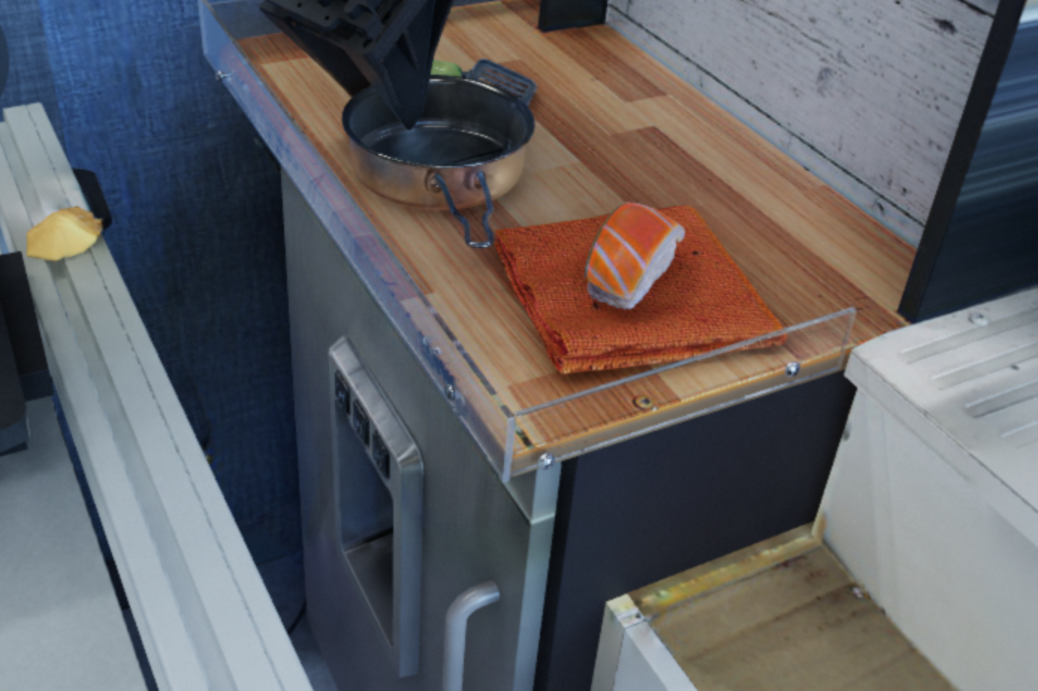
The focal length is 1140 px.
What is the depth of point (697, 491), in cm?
50.9
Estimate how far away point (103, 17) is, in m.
0.744
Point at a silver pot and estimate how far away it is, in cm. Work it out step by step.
Location: (477, 148)
Edges: (344, 110), (517, 180)
Apparent size = sqrt((517 - 344)**2 + (180 - 110)**2) = 187 px
Real size ~ 9.7 cm
Distance from the camera = focal length * real size / apparent size = 1140 * 9.7 / 187 = 59.1 cm
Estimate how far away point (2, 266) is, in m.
0.502
